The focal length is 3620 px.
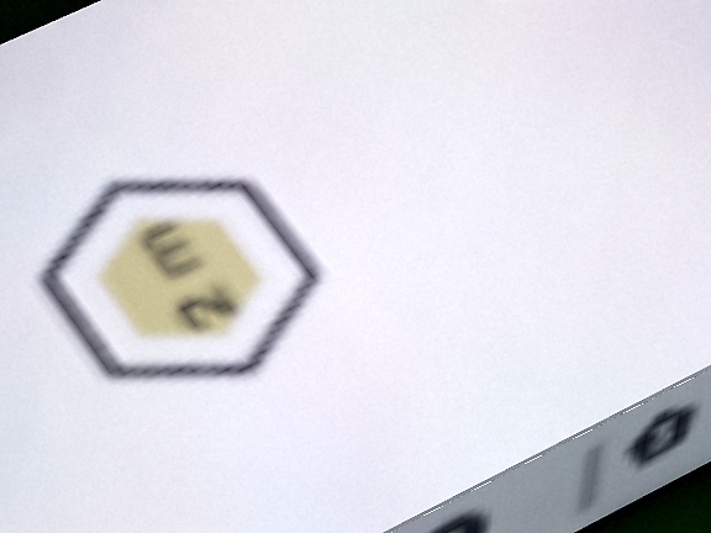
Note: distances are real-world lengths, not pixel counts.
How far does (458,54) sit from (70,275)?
2.93 inches

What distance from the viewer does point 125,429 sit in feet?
1.734

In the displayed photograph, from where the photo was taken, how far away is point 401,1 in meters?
0.580

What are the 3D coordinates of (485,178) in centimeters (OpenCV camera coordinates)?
(2.0, -1.4, 55.9)

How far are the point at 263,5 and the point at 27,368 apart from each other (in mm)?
79

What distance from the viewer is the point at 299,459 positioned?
20.72 inches

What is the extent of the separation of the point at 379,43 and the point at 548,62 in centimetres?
2.7

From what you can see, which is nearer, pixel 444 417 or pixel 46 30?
pixel 444 417

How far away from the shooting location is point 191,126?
563 mm

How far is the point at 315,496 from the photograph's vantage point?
0.523 meters

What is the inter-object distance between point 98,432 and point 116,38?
0.076 metres

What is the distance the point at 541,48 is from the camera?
57.5cm

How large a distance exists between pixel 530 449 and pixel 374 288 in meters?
0.037

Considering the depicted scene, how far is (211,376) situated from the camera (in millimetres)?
535

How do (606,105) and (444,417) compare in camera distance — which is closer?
(444,417)

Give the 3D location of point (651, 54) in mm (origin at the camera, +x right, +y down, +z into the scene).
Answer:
(47, -34, 575)

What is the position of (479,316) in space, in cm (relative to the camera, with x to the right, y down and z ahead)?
(1.9, 0.8, 54.3)

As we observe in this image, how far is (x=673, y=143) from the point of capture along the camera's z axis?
1.851 feet

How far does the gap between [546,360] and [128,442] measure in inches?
2.50

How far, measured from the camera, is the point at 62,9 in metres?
0.616
